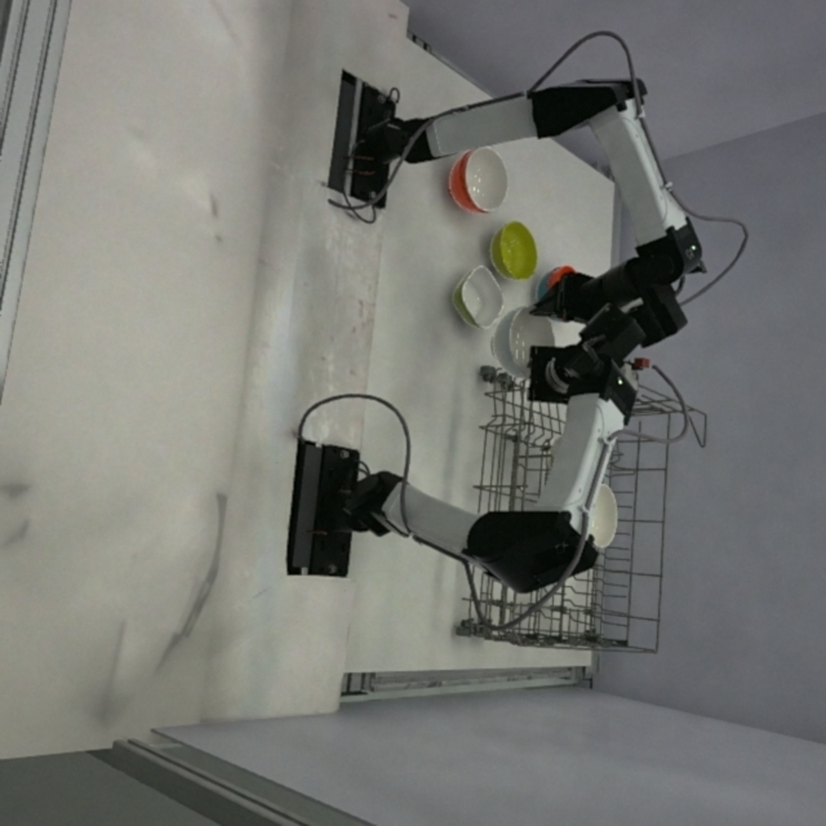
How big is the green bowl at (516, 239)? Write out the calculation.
True size ~ 11.9 cm
Edge pixels: (514, 221), (514, 280)
Apparent size = 280 - 221 = 59 px
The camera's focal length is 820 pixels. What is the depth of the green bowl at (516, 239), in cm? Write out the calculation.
Depth = focal length * true size / apparent size = 820 * 11.9 / 59 = 165.4 cm
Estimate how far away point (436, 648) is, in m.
1.411
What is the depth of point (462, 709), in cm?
138.7
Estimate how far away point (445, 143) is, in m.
1.239
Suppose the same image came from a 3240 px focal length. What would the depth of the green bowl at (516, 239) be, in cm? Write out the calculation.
Depth = focal length * true size / apparent size = 3240 * 11.9 / 59 = 653.5 cm
